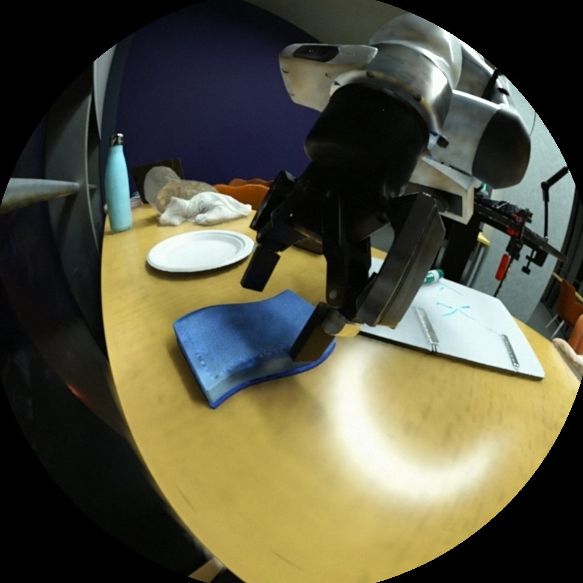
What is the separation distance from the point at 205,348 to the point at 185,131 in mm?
1956

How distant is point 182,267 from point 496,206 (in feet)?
2.465

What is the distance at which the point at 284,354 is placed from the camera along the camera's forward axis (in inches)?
5.09

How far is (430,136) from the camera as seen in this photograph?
9.4 cm

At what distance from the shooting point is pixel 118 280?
21.8 centimetres

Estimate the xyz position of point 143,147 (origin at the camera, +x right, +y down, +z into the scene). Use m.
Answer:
(-1.148, -1.122, 1.059)

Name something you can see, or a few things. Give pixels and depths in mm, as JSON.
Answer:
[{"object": "light blue bottle", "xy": [122, 208], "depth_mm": 376}, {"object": "white plate", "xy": [177, 247], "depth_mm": 320}, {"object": "white cloth", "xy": [209, 214], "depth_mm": 448}]

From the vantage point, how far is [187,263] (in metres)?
0.270

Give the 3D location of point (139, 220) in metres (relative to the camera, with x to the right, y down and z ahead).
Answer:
(-0.476, -0.222, 0.509)

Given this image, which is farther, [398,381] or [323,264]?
[323,264]

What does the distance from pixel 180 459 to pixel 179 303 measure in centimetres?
15.3

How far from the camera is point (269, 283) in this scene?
9.59 inches

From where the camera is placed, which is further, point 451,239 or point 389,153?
point 451,239

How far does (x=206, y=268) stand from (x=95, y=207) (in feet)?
5.489

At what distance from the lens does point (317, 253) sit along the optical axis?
33.5 cm

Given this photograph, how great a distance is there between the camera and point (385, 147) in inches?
3.26

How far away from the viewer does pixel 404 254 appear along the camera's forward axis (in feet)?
0.235

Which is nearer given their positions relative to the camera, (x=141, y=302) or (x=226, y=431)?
(x=226, y=431)
